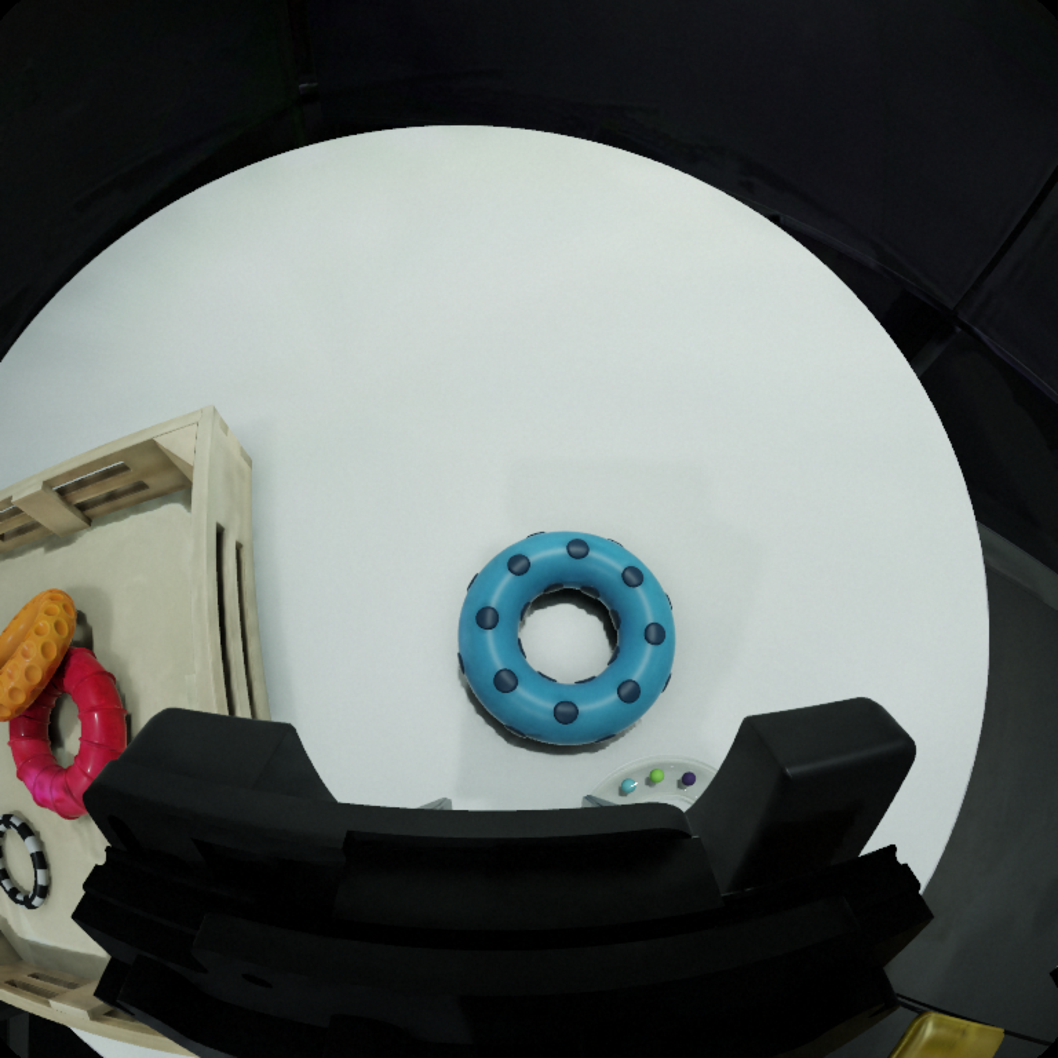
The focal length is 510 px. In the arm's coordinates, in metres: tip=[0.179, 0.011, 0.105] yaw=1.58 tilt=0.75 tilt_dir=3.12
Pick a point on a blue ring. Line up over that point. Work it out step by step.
Blue ring: pixel (623, 590)
Spot straight below the gripper: (512, 791)
Offset right in the picture ≈ 0.050 m
Offset up in the picture ≈ 0.086 m
Picture right, in the arm's axes = (cos(yaw), sin(yaw)) = (cos(1.58), sin(1.58)) = (-0.009, 1.000)
Picture up, in the arm's axes = (-sin(yaw), cos(yaw)) = (-1.000, -0.009)
Move = offset right × picture right + offset up × picture up = 0.050 × (-0.009, 1.000) + 0.086 × (-1.000, -0.009) = (-0.086, 0.049) m
Target = tip + move = (0.179, 0.011) + (-0.086, 0.049) = (0.093, 0.060) m
Distance to move = √((-0.086)² + 0.049²) = 0.099 m
Lined up before the move (within 0.02 m)? 0.099 ≥ 0.02, so no
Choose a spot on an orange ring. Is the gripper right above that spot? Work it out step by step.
Orange ring: pixel (24, 660)
Spot straight below the gripper: (512, 791)
Offset right in the picture ≈ -0.237 m
Offset up in the picture ≈ 0.032 m
Picture right, in the arm's axes = (cos(yaw), sin(yaw)) = (cos(1.58), sin(1.58)) = (-0.009, 1.000)
Picture up, in the arm's axes = (-sin(yaw), cos(yaw)) = (-1.000, -0.009)
Move = offset right × picture right + offset up × picture up = -0.237 × (-0.009, 1.000) + 0.032 × (-1.000, -0.009) = (-0.030, -0.237) m
Target = tip + move = (0.179, 0.011) + (-0.030, -0.237) = (0.149, -0.226) m
Distance to move = √((-0.030)² + (-0.237)²) = 0.239 m
Lined up (within 0.02 m)? 0.239 ≥ 0.02, so no
